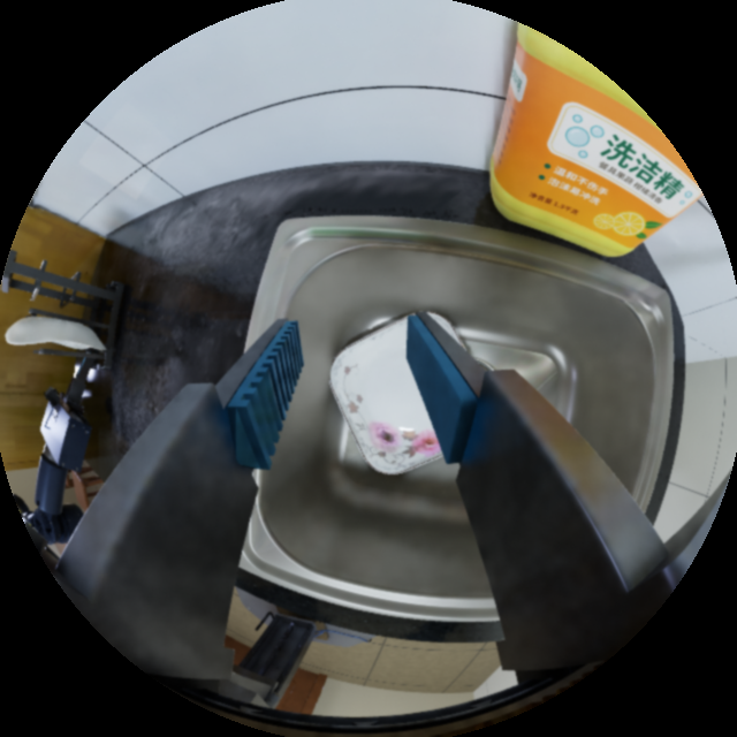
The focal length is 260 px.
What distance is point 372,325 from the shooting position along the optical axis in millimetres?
370

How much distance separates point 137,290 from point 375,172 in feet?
1.167

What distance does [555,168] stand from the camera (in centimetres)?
9.3

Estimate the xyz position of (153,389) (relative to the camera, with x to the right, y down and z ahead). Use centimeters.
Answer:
(-25.7, 2.6, 23.7)

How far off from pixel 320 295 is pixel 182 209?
269 millimetres

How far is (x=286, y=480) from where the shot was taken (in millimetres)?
259

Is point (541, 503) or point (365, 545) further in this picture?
point (365, 545)

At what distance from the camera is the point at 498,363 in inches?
13.48

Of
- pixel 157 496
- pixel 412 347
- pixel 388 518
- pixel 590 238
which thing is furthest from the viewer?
pixel 388 518

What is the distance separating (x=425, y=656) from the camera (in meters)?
0.828

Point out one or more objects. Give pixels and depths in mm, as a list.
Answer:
- white plate [78,335]: 186 mm
- metal dish rack [92,290]: 212 mm

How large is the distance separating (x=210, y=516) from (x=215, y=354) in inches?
9.07

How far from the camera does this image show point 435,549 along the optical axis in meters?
0.250

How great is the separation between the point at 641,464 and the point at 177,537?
1.099 feet

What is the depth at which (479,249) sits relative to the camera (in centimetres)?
18.7

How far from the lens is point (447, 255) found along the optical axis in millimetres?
198

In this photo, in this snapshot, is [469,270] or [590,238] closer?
[590,238]

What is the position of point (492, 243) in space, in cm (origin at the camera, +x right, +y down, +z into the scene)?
(10.2, -10.3, 18.0)
